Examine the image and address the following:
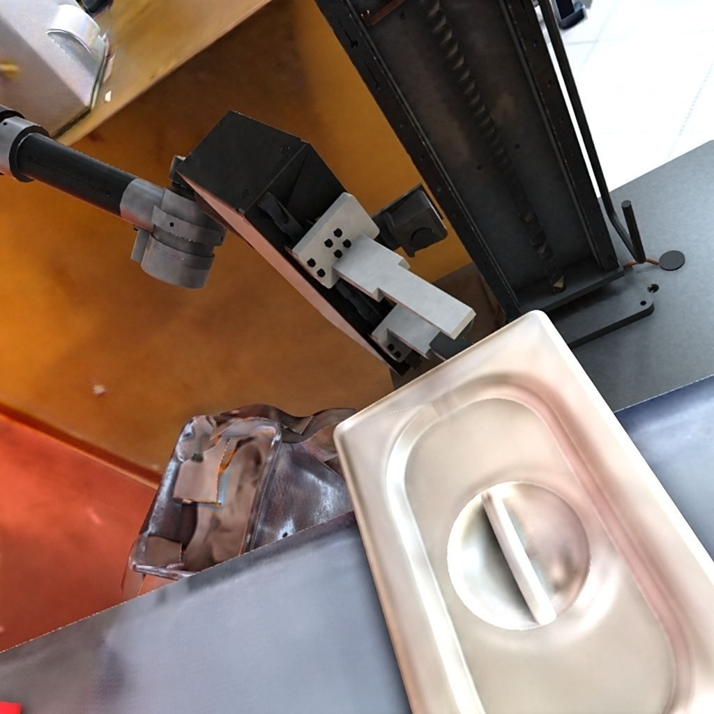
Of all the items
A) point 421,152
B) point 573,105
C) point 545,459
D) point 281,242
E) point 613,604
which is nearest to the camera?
point 613,604

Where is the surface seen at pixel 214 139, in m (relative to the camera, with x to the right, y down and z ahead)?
(-0.074, -0.112, 0.324)

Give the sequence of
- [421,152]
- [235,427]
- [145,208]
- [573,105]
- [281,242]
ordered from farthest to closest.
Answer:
[235,427] > [573,105] > [421,152] > [145,208] > [281,242]

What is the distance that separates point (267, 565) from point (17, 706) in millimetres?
162

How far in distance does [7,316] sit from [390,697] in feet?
2.790

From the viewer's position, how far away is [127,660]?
1.018ft

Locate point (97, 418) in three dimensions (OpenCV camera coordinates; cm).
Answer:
(-45.8, 10.8, 111.1)

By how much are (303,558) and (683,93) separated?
1.446 m

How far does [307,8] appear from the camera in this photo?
0.634 meters

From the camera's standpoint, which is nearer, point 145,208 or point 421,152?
point 145,208

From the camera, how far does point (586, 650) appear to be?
0.204 metres

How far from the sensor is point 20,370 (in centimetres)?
98.5

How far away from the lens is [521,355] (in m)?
0.266

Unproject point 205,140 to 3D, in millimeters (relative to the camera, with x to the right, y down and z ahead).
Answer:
(-79, -113, 329)

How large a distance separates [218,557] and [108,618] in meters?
0.700

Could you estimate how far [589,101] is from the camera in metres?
1.479

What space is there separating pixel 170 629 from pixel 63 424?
0.911 m

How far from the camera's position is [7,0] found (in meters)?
0.659

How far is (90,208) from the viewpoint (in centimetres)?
77.4

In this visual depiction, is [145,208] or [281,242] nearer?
[281,242]

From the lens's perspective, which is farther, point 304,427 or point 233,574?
point 304,427

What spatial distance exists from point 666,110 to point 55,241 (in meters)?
1.245

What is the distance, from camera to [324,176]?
28.7 cm
